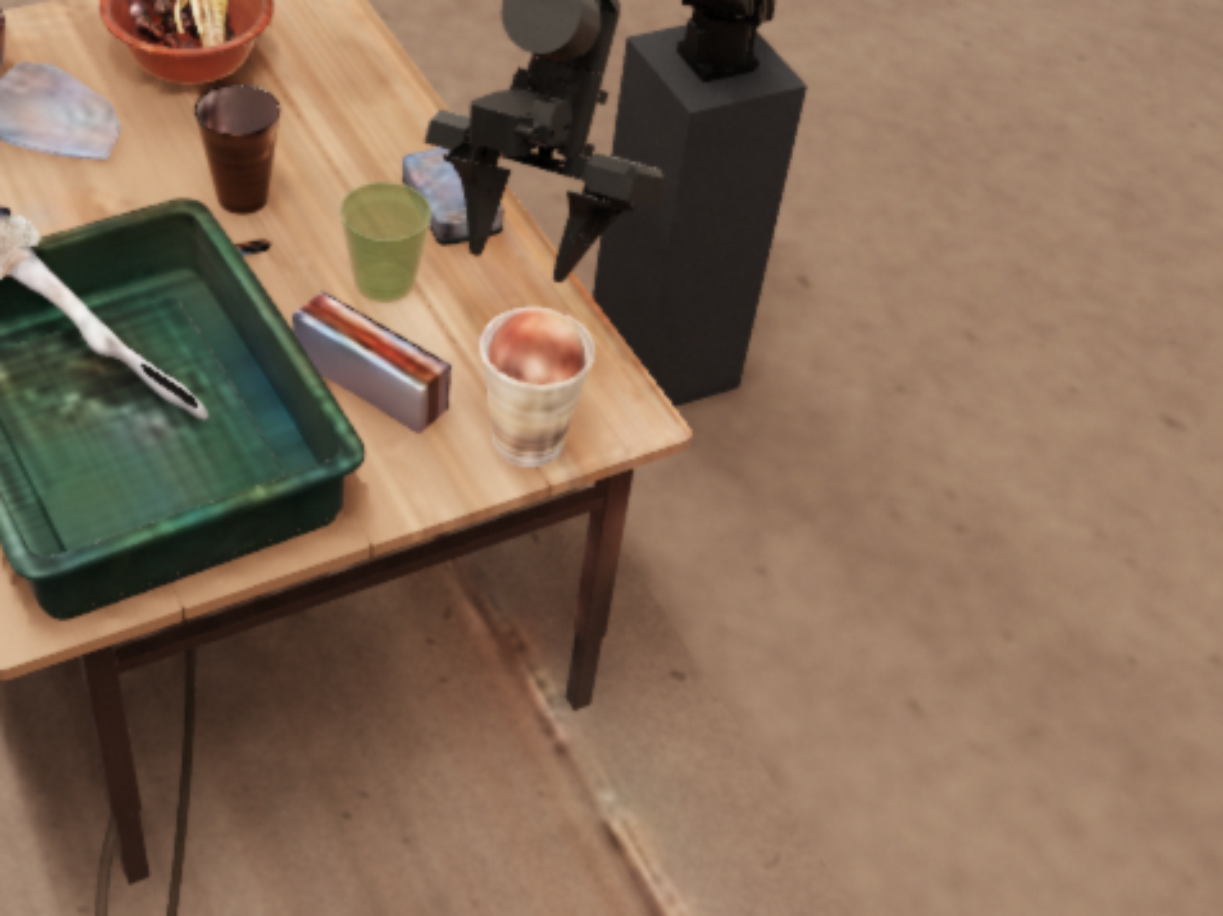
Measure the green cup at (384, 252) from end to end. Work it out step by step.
True size ≈ 10.4 cm
Endpoints: (384, 182), (384, 302)
Size in pixels = 302 - 182 = 120 px
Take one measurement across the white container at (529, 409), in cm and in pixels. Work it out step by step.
True size ≈ 7.3 cm
Endpoints: (487, 387), (581, 387)
Size in pixels = 581 - 487 = 94 px
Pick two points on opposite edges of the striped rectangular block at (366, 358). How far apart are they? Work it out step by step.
True size ≈ 14.9 cm
Endpoints: (292, 314), (448, 407)
Size in pixels = sqrt((448 - 292)^2 + (407 - 314)^2) = 182 px
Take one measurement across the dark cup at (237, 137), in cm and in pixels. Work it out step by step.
True size ≈ 11.6 cm
Endpoints: (237, 84), (237, 215)
Size in pixels = 215 - 84 = 131 px
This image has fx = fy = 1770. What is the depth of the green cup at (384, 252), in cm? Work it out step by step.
Distance = focal length * true size / size in pixels = 1770 * 10.4 / 120 = 153.4 cm
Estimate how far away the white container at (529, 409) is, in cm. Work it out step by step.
Distance = focal length * true size / size in pixels = 1770 * 7.3 / 94 = 137.5 cm
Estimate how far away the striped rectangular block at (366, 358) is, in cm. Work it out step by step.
Distance = focal length * true size / size in pixels = 1770 * 14.9 / 182 = 144.9 cm
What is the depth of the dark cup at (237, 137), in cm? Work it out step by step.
Distance = focal length * true size / size in pixels = 1770 * 11.6 / 131 = 156.7 cm
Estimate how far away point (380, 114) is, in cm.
173.7
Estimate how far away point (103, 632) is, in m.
1.293
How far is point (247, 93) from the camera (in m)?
1.585
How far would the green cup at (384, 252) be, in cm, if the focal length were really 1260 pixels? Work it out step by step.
Distance = focal length * true size / size in pixels = 1260 * 10.4 / 120 = 109.2 cm
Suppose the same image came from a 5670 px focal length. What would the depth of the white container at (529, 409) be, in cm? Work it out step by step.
Distance = focal length * true size / size in pixels = 5670 * 7.3 / 94 = 440.3 cm
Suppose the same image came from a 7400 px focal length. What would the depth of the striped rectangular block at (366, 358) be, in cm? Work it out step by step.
Distance = focal length * true size / size in pixels = 7400 * 14.9 / 182 = 605.8 cm
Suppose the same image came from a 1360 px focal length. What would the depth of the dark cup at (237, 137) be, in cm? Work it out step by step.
Distance = focal length * true size / size in pixels = 1360 * 11.6 / 131 = 120.4 cm
